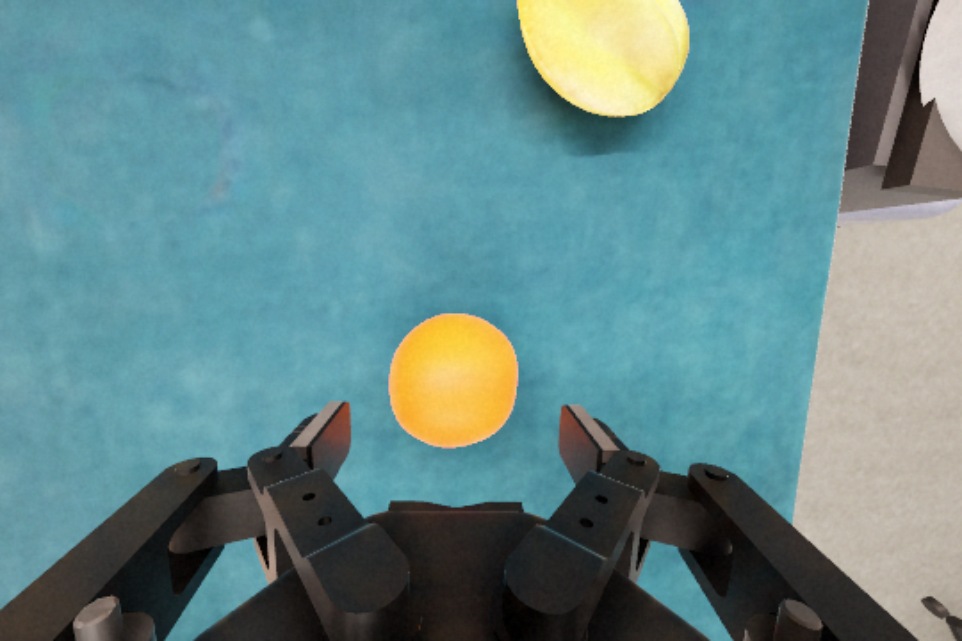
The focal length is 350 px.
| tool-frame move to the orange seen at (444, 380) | left: 5 millimetres; up: 9 millimetres; forward: 23 millimetres |
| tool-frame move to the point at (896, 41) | right: 283 millimetres; up: 204 millimetres; forward: 108 millimetres |
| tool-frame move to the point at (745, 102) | right: 183 millimetres; up: 164 millimetres; forward: 100 millimetres |
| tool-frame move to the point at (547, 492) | right: 69 millimetres; down: 106 millimetres; forward: 99 millimetres |
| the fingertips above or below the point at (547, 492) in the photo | above |
